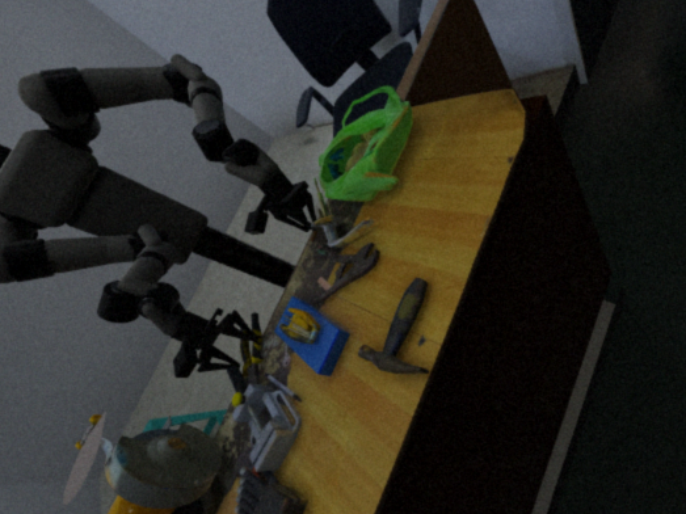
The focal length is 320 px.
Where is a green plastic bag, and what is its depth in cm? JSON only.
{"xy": [331, 178], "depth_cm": 71.2}
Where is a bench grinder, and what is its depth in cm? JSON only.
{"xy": [163, 502], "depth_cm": 49.7}
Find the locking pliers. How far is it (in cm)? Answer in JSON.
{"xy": [363, 264], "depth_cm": 57.2}
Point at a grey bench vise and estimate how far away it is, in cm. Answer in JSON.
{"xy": [274, 437], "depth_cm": 50.8}
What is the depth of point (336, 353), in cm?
53.4
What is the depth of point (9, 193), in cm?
69.1
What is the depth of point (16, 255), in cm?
67.7
